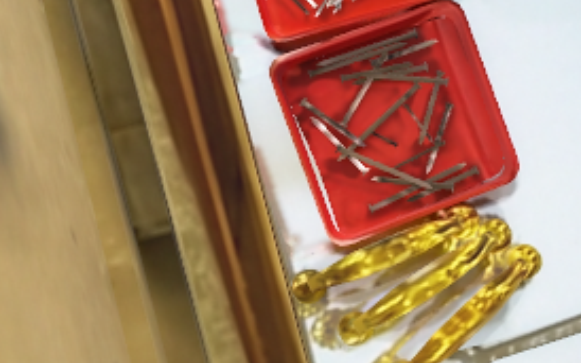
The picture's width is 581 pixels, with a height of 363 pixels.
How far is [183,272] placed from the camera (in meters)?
0.62

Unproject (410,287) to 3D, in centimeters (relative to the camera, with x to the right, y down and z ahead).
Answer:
(6.5, 5.8, 62.1)

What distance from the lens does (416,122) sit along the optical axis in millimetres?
649

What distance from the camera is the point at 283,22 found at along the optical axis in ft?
2.17

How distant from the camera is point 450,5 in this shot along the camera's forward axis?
0.64m

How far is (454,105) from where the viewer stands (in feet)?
2.13

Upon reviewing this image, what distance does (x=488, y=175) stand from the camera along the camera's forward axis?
0.65 meters

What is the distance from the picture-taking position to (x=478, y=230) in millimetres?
649

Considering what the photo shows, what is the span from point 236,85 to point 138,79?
0.195 feet

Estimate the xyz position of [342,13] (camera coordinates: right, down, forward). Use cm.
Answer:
(3.0, -9.8, 65.9)

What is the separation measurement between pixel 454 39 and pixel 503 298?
0.15 metres

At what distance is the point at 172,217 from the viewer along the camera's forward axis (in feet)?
2.07

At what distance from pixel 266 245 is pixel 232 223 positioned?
0.074 feet

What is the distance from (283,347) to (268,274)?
0.04m

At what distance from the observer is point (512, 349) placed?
63.9cm

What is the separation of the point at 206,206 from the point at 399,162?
11.3cm

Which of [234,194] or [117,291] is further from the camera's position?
[234,194]

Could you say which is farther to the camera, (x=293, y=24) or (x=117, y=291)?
(x=293, y=24)

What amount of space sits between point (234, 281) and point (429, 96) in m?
0.15

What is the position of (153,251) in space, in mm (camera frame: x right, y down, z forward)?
(-74, 38, 617)
